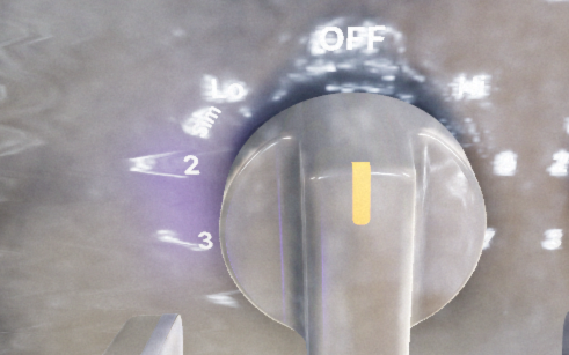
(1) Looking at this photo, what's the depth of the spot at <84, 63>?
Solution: 157 mm
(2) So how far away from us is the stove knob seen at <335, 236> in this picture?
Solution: 132 mm
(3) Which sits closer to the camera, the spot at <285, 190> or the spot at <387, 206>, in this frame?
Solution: The spot at <387, 206>
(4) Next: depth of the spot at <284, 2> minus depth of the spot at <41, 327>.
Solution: -39 mm
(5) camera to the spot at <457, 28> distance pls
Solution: 151 mm
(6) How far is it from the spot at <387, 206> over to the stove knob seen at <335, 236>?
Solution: 10 mm
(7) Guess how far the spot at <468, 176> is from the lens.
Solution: 149 mm
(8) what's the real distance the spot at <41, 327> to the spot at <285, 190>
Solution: 74 mm
